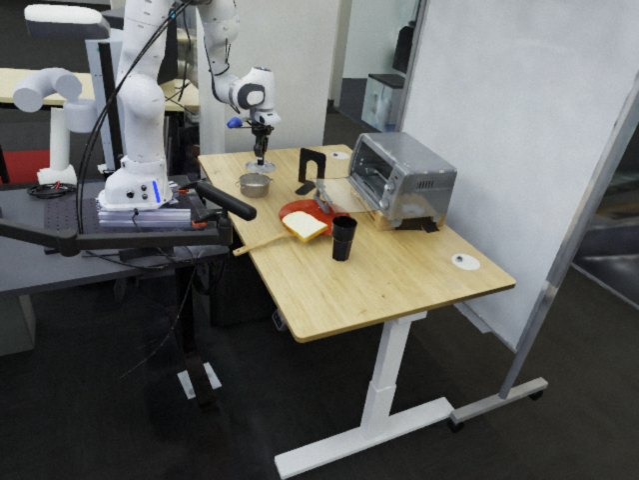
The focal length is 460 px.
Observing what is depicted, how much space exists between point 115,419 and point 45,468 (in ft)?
0.819

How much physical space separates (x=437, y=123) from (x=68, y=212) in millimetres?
1479

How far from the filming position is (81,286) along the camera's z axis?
2.284 m

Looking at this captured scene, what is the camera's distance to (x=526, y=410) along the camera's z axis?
1.909 m

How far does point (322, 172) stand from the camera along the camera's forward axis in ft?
6.004

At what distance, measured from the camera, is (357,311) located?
124.4 centimetres

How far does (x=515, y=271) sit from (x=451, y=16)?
103.9 centimetres

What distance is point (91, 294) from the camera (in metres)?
2.241

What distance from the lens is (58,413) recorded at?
5.481 feet

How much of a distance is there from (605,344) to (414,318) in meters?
1.574

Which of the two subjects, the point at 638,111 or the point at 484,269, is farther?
the point at 484,269

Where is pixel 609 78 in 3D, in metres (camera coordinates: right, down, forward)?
(0.830, -0.461, 1.303)

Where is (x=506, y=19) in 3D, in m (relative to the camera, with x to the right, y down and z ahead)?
(0.654, -0.770, 1.593)

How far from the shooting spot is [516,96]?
5.233 ft

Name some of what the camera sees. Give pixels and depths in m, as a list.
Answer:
- bread slice [304,223]: 1.517 m
- steel pot [254,182]: 1.828 m
- black cup [340,250]: 1.414 m
- grey mini oven [409,173]: 1.470 m
- wooden spatula [279,236]: 1.486 m
- black bookend [311,154]: 1.818 m

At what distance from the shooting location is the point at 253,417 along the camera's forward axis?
5.716 feet

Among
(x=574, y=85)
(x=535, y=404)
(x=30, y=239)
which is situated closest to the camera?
(x=30, y=239)

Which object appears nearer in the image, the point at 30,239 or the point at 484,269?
the point at 30,239
